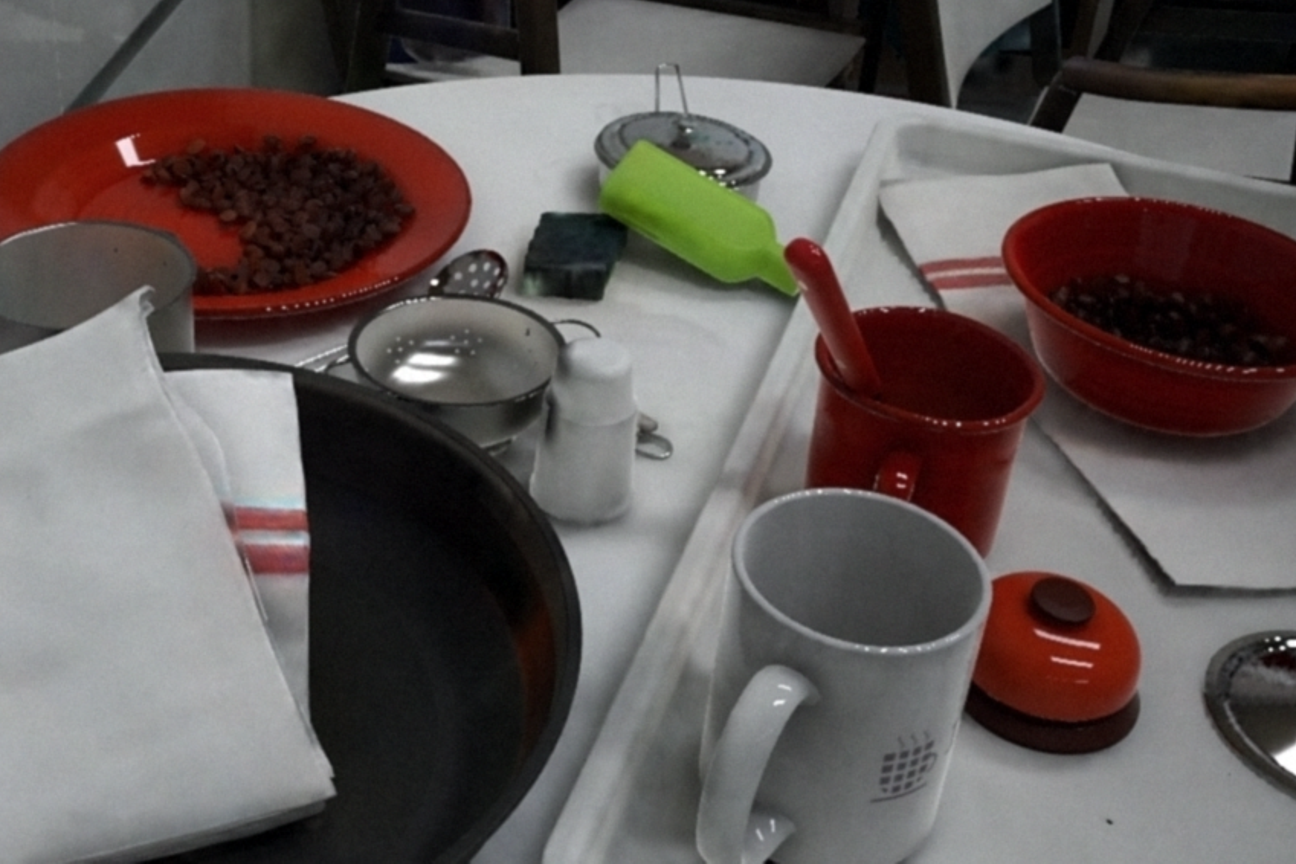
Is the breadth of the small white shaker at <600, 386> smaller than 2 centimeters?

No

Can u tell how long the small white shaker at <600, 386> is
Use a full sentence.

The longest measurement of the small white shaker at <600, 386> is around 7.8 centimeters.

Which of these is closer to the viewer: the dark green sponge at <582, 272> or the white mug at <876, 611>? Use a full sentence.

When the dark green sponge at <582, 272> and the white mug at <876, 611> are compared by distance to the camera, the closer is the white mug.

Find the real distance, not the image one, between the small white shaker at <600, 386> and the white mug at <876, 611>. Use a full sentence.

Between the small white shaker at <600, 386> and the white mug at <876, 611>, the distance is 15.0 centimeters.

